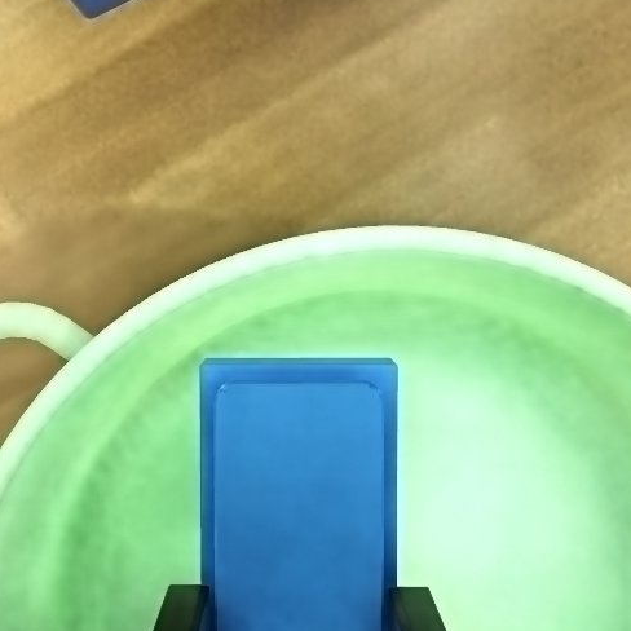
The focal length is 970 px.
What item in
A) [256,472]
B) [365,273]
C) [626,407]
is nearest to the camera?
[256,472]

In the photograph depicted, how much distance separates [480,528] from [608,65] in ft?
0.35

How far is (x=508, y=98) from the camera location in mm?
217

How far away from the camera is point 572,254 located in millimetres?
218

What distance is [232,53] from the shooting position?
21.5 cm

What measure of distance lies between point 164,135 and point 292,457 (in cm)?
9.4

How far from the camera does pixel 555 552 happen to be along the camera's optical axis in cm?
21.7

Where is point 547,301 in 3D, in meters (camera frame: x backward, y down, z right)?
(-0.180, -0.003, 0.043)

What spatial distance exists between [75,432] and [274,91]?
87 millimetres

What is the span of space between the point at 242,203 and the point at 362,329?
3.9 cm

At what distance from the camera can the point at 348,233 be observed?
6.33 inches

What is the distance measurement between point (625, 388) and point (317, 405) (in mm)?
78

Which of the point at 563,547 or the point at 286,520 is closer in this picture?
the point at 286,520

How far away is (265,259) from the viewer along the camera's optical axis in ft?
0.53

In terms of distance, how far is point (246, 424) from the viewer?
15.1cm

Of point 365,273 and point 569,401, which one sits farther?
point 569,401

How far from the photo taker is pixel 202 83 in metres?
0.21

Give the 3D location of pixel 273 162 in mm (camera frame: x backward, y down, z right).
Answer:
(-216, -34, -9)

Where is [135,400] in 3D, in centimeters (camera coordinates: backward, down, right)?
(-20.3, 1.8, -3.8)

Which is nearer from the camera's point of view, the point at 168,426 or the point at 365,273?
the point at 365,273

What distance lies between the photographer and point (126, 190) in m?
0.22

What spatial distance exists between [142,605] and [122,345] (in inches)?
3.17

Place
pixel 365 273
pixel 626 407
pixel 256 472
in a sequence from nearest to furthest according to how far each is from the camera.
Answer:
pixel 256 472 < pixel 365 273 < pixel 626 407
